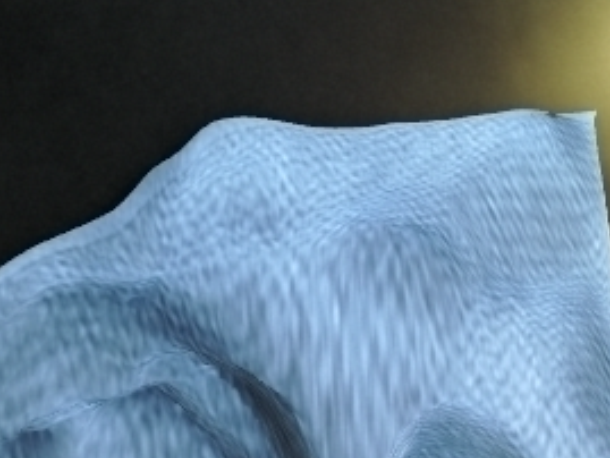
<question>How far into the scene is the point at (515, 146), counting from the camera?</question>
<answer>25.0 cm.</answer>
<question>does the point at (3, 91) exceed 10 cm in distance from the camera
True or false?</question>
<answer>True.</answer>
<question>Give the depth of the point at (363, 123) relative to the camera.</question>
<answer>23.7 cm.</answer>
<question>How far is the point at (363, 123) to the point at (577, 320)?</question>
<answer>13.2 cm.</answer>
